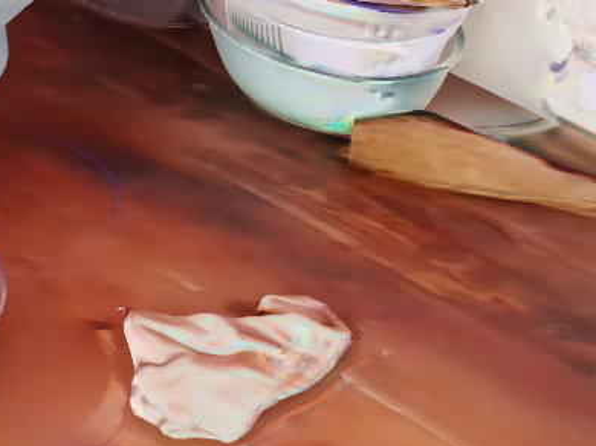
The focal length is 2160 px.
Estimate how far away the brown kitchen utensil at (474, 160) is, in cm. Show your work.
True span: about 5.4 cm
Edges: (468, 190), (480, 133)
Span in pixels = sqrt((480 - 468)^2 + (190 - 133)^2) = 58 px
Distance = focal length * true span / span in pixels = 2160 * 5.4 / 58 = 201.1 cm
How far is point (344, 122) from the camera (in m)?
1.956
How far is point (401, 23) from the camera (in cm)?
189.6
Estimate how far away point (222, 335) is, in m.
1.599
